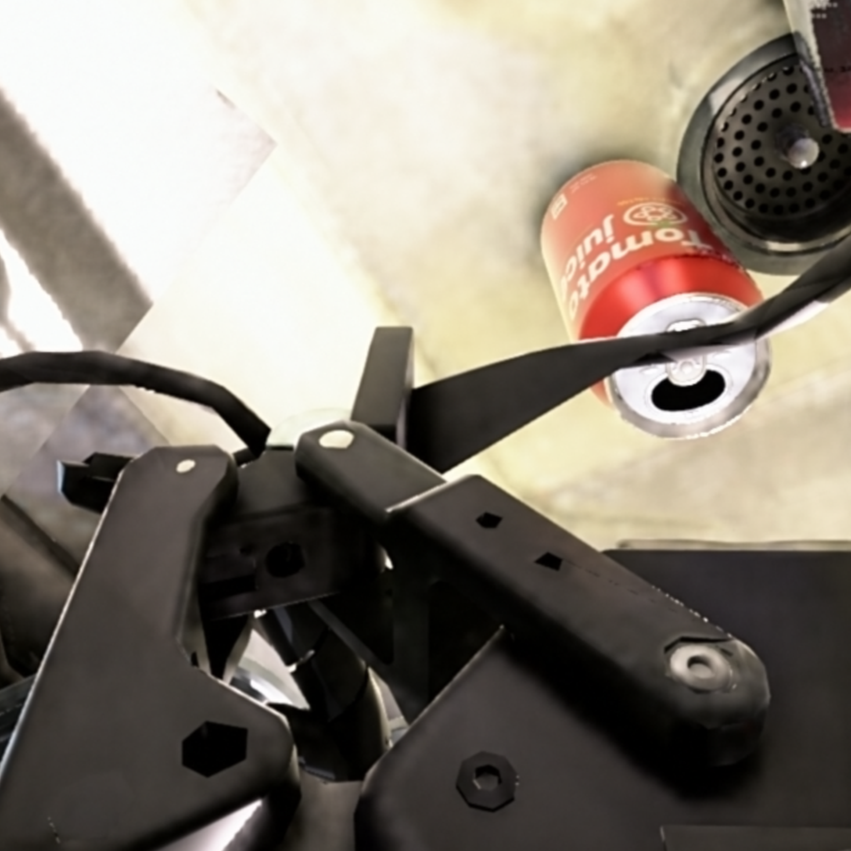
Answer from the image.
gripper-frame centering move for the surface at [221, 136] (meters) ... 0.079 left, 0.039 up
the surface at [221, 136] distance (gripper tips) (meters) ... 0.089
